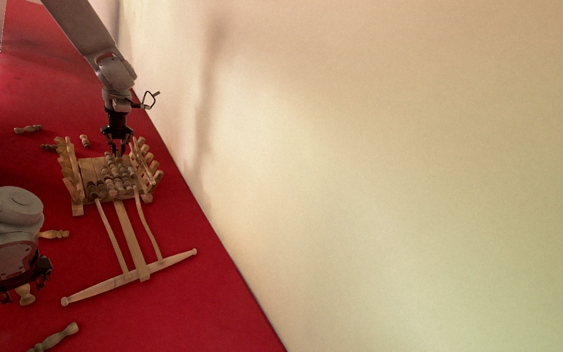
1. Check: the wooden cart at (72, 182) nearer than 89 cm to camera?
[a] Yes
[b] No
[a] Yes
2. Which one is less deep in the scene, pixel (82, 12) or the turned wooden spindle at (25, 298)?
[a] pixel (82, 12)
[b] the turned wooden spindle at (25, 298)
[b] the turned wooden spindle at (25, 298)
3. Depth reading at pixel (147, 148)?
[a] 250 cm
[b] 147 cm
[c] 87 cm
[c] 87 cm
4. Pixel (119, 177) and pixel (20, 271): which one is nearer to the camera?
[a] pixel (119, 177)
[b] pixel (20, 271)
[b] pixel (20, 271)
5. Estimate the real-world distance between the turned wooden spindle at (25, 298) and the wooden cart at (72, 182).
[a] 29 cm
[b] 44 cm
[a] 29 cm
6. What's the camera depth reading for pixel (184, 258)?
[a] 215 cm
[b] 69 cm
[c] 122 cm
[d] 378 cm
[b] 69 cm
